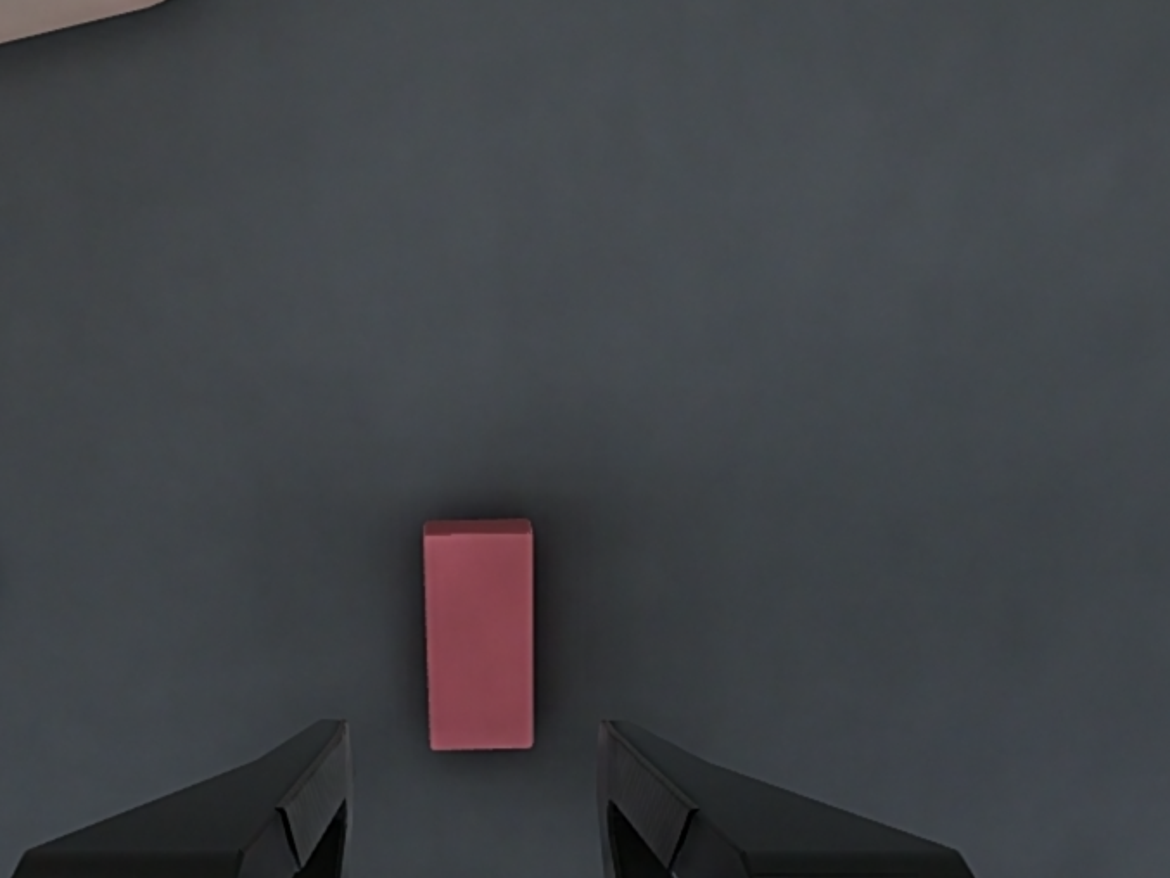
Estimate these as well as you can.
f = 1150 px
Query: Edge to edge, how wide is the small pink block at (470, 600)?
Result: approximately 19 mm
